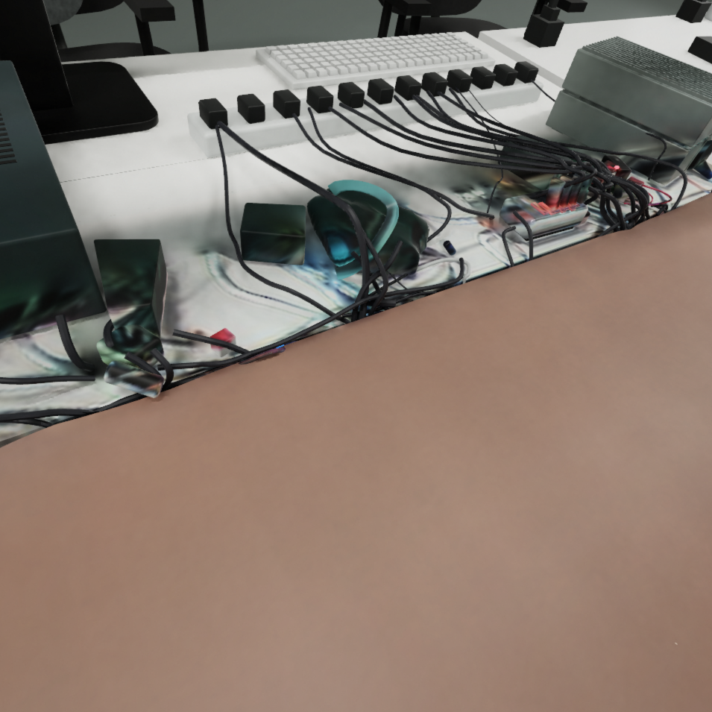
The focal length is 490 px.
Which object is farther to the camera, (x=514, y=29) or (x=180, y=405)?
(x=514, y=29)

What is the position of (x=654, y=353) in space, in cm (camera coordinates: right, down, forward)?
(28.4, -0.3, 47.1)

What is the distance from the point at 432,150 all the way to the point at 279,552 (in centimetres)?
57.4

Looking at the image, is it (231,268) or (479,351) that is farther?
(231,268)

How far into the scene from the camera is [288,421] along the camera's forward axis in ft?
1.209

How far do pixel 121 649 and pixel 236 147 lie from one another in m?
0.534

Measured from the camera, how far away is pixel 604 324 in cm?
48.8

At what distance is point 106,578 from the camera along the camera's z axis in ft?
0.934

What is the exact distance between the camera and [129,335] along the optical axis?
0.376m

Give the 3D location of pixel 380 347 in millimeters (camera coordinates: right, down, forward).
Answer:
(21, -8, 429)

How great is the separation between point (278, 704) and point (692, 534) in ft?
0.992

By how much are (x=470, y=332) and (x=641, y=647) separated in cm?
26.1

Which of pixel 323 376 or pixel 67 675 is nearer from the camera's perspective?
pixel 67 675

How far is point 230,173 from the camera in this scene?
1.906 ft

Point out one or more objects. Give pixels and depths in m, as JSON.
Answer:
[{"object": "keyboard", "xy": [423, 57], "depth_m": 0.864}, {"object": "black cable", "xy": [279, 342], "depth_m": 0.410}]

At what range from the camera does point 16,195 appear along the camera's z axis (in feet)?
1.201

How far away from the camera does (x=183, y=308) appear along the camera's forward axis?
1.426ft

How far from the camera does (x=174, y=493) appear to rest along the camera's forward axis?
0.322 m
